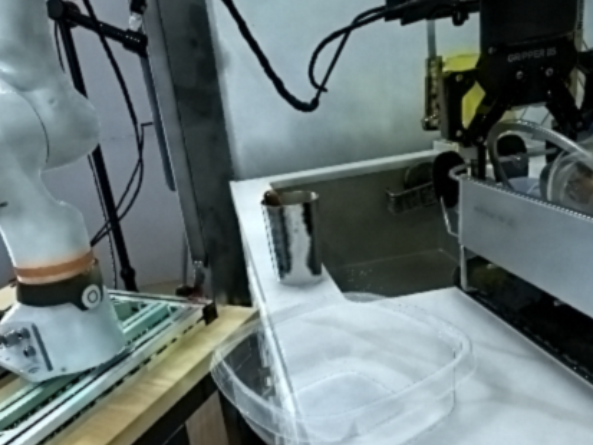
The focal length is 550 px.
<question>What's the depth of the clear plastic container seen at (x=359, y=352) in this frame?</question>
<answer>46.9 cm</answer>
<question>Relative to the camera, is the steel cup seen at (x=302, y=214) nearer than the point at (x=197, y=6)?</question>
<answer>Yes</answer>
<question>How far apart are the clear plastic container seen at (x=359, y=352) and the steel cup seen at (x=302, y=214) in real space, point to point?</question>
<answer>18.9 cm</answer>
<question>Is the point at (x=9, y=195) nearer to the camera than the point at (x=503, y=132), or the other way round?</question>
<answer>The point at (x=503, y=132)</answer>
